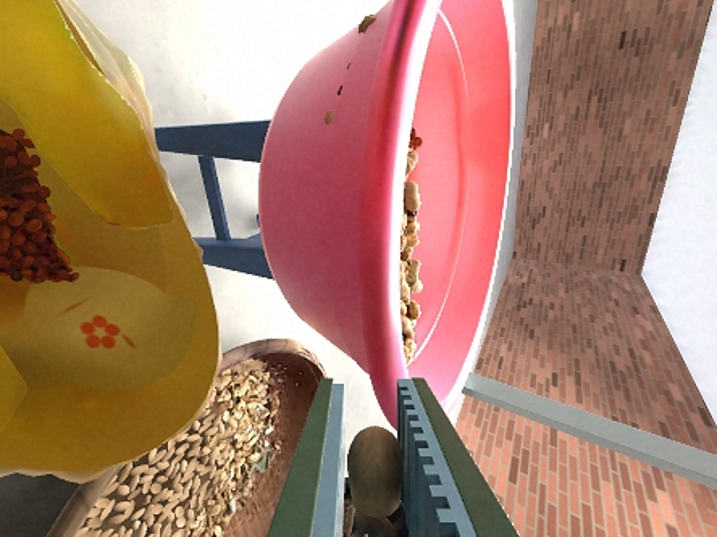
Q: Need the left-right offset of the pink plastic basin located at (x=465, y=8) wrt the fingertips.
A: 9.7 centimeters right.
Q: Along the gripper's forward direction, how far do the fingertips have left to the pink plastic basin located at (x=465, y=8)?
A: 20.0 centimeters.
